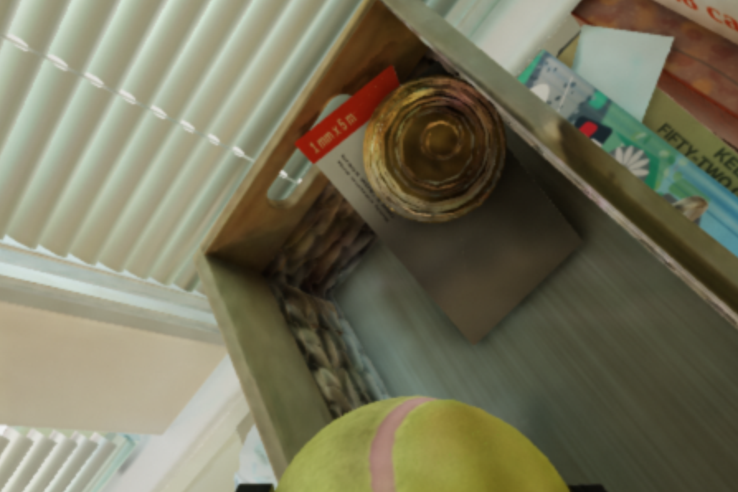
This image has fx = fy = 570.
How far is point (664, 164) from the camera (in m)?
0.29
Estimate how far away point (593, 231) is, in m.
0.30
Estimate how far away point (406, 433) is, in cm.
9.8
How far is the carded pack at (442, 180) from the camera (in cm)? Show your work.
Real size ≈ 14.0 cm
Edge pixels: (361, 89), (536, 286)
Size in the image = √((536 − 361)² + (286 − 89)²) = 264 px
Distance = focal length × real size / size in the image = 570 × 14.0 / 264 = 30.2 cm
